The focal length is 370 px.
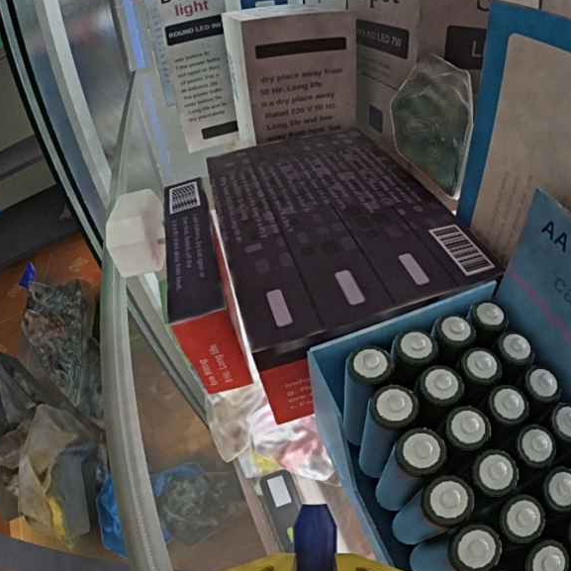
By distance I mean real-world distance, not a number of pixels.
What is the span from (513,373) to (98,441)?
1187 mm

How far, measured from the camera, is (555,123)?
78mm

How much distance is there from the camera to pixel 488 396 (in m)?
0.09

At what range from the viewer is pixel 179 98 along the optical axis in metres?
0.29

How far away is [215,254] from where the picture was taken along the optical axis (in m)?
0.14

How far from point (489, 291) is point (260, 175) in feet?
0.37

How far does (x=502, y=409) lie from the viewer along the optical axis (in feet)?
0.27

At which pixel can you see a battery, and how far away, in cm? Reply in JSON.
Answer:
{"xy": [437, 508], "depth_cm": 6.8}

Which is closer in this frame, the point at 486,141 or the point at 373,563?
the point at 373,563

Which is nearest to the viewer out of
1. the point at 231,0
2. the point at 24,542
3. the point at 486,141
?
the point at 486,141

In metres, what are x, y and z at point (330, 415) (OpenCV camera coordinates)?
(0.012, 0.035, 0.095)

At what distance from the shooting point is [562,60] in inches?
2.64

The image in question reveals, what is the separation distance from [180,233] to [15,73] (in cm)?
19.6

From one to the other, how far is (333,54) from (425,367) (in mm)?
168

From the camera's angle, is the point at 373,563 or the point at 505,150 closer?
the point at 373,563

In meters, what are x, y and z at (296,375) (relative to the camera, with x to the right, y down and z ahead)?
(0.003, 0.029, 0.117)

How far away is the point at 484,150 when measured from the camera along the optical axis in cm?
11.2

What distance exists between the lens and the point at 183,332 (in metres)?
0.12
